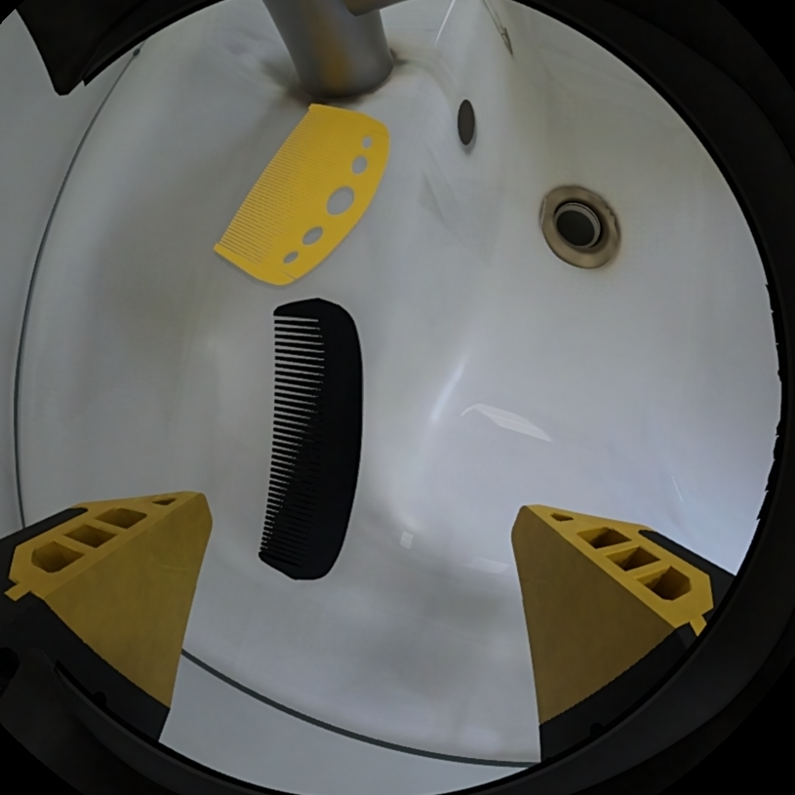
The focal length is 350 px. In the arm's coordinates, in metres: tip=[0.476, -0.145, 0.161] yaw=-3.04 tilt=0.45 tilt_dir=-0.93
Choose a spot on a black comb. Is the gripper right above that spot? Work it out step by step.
Black comb: pixel (321, 539)
Going straight down, the gripper lands at: (400, 458)
Error right in the image ≈ -0.024 m
Error up in the image ≈ -0.027 m
Image right, in the arm's axes = (cos(yaw), sin(yaw)) = (cos(-3.04), sin(-3.04)) = (-0.995, -0.101)
Image up, in the arm's axes = (-sin(yaw), cos(yaw)) = (0.101, -0.995)
Move = error right * image right + error up * image up = -0.024 * (-0.995, -0.101) + (-0.027) * (0.101, -0.995) = (0.021, 0.029) m
Goal = tip + move = (0.476, -0.145) + (0.021, 0.029) = (0.497, -0.116) m
Length of the move = sqrt(0.021^2 + 0.029^2) = 0.036 m
Lined up (within 0.02 m)? 0.036 >= 0.02, so no
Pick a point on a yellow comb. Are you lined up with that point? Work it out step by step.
Yellow comb: pixel (337, 131)
Going straight down, the gripper lands at: (400, 458)
Error right in the image ≈ -0.025 m
Error up in the image ≈ 0.146 m
Image right, in the arm's axes = (cos(yaw), sin(yaw)) = (cos(-3.04), sin(-3.04)) = (-0.995, -0.101)
Image up, in the arm's axes = (-sin(yaw), cos(yaw)) = (0.101, -0.995)
Move = error right * image right + error up * image up = -0.025 * (-0.995, -0.101) + 0.146 * (0.101, -0.995) = (0.040, -0.143) m
Goal = tip + move = (0.476, -0.145) + (0.040, -0.143) = (0.516, -0.288) m
Length of the move = sqrt(0.040^2 + (-0.143)^2) = 0.148 m
Lined up (within 0.02 m)? 0.148 >= 0.02, so no
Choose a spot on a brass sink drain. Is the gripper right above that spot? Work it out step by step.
Brass sink drain: pixel (604, 248)
Going straight down, the gripper lands at: (400, 458)
Error right in the image ≈ 0.140 m
Error up in the image ≈ 0.141 m
Image right, in the arm's axes = (cos(yaw), sin(yaw)) = (cos(-3.04), sin(-3.04)) = (-0.995, -0.101)
Image up, in the arm's axes = (-sin(yaw), cos(yaw)) = (0.101, -0.995)
Move = error right * image right + error up * image up = 0.140 * (-0.995, -0.101) + 0.141 * (0.101, -0.995) = (-0.125, -0.154) m
Goal = tip + move = (0.476, -0.145) + (-0.125, -0.154) = (0.351, -0.299) m
Length of the move = sqrt((-0.125)^2 + (-0.154)^2) = 0.198 m
Lined up (within 0.02 m)? 0.198 >= 0.02, so no
